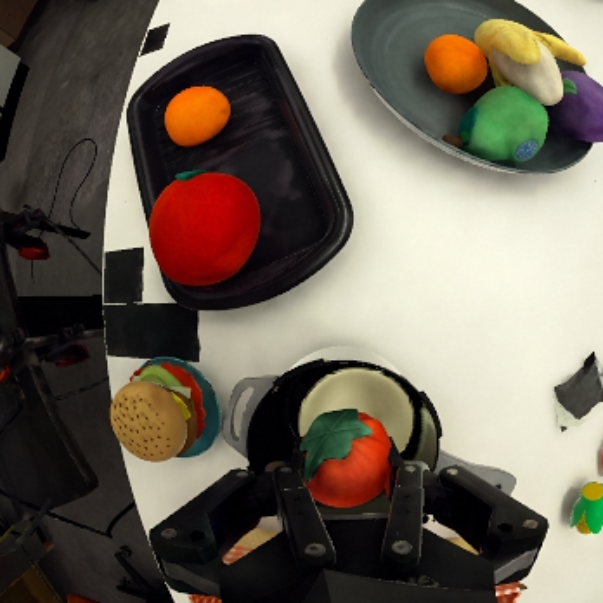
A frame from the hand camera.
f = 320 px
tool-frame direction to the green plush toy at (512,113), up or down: Up.
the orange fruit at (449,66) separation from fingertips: 0.294 metres.
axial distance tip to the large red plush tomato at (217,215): 0.005 metres.
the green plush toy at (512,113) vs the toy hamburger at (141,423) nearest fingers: The toy hamburger.
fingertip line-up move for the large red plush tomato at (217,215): 0.074 metres to the left, 0.138 metres up.
